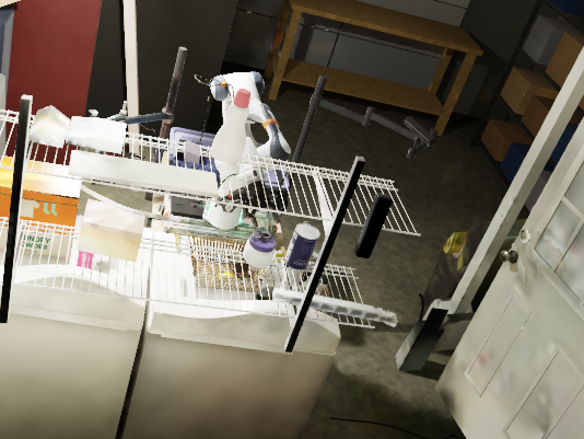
1. The dark purple canister seen at <301, 260> and the long flat slab seen at <124, 174>: which of them is farther from the lens? Use a full sentence.
Ranking the dark purple canister seen at <301, 260> and the long flat slab seen at <124, 174> by depth, the farther comes out as the dark purple canister.
2. What's the spatial distance between the long flat slab seen at <124, 174> and the white block seen at <85, 127>? Use a full sentence.
The Euclidean distance from the long flat slab seen at <124, 174> to the white block seen at <85, 127> measures 0.22 m.
3. what depth is the long narrow strip seen at <336, 305> at
Use a full sentence.
From where the picture was taken, the long narrow strip seen at <336, 305> is about 2.35 m away.
4. How far off is the white block seen at <85, 127> from whoever took this picture? Use a full sentence.
In camera coordinates, the white block seen at <85, 127> has a depth of 2.05 m.
5. What depth would a depth sensor at the camera report for the spot at pixel <173, 373>? Use a full sentence.
In camera coordinates, the spot at pixel <173, 373> has a depth of 2.65 m.
6. Say how far the long narrow strip seen at <336, 305> is from the spot at pixel <173, 373>. Use a full sentence.
The distance separating the long narrow strip seen at <336, 305> and the spot at pixel <173, 373> is roughly 0.70 m.
7. From the camera, how far is the spot at pixel <89, 200>? Use a full sentence.
The depth at the spot at pixel <89, 200> is 2.23 m.
